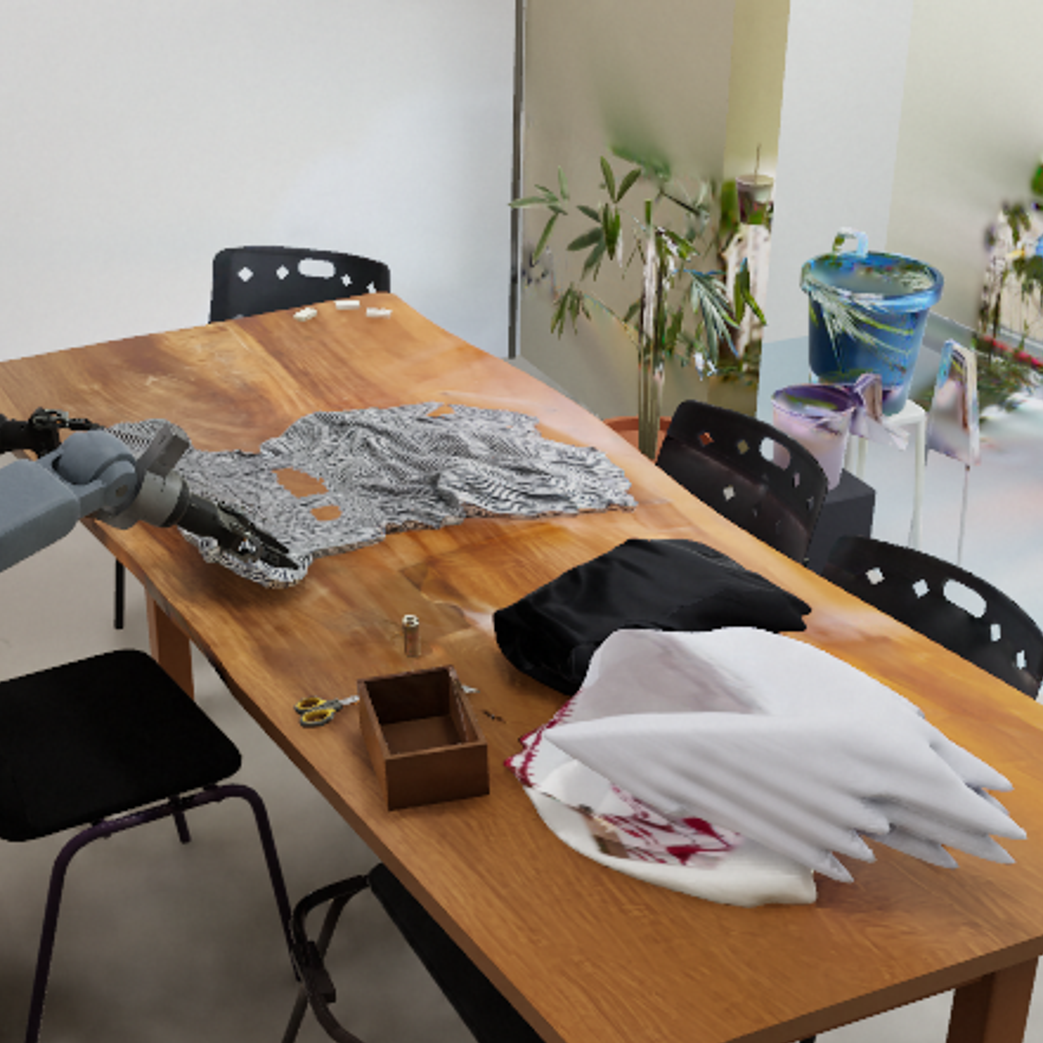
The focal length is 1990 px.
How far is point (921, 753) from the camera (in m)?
2.34
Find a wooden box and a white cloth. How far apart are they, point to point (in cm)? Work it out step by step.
Wooden box: pixel (431, 710), depth ≈ 270.6 cm
White cloth: pixel (613, 776), depth ≈ 243.9 cm
Gap across the image ≈ 24.4 cm
Depth gap = 270.6 - 243.9 = 26.7 cm
Straight-line distance = √(gap across the image² + depth gap²) = √(24.4² + 26.7²) = 36.2 cm
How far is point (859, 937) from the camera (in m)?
2.31
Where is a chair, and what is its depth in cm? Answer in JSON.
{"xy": [17, 739], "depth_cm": 322.5}
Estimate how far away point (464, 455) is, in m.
3.43
